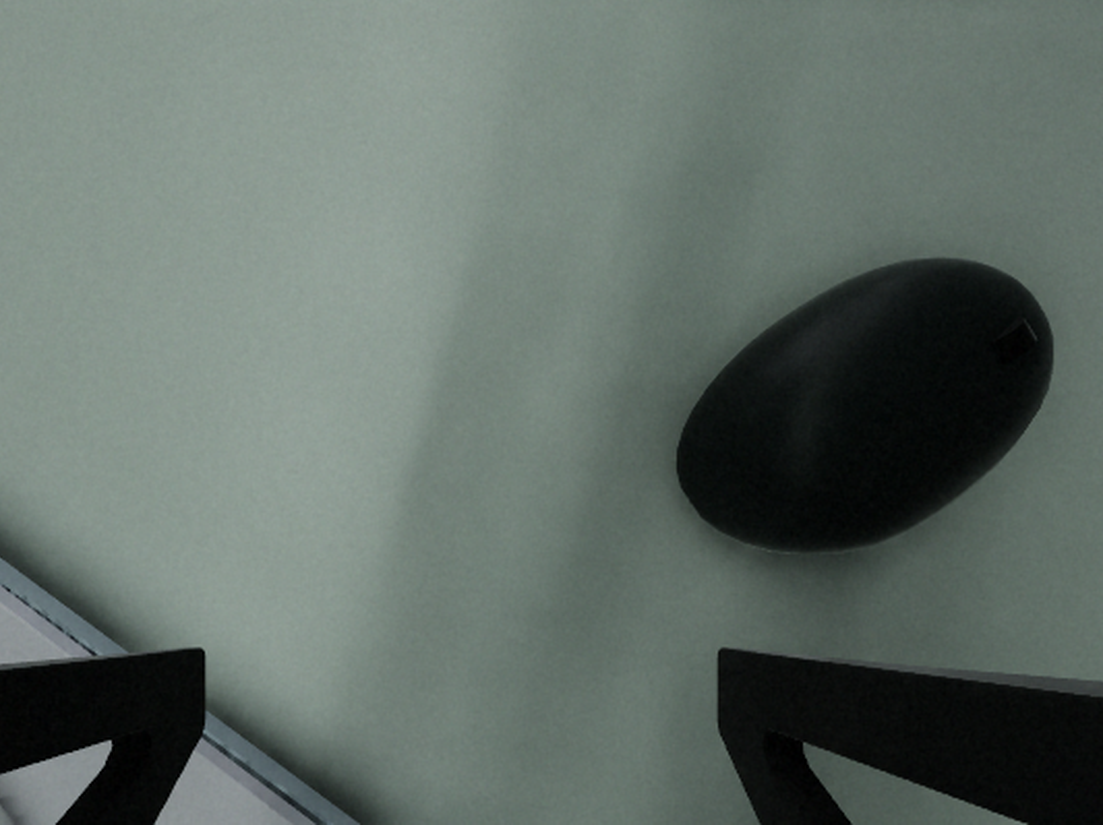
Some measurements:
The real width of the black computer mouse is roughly 5.8 cm.
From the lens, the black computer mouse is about 12.0 cm away.
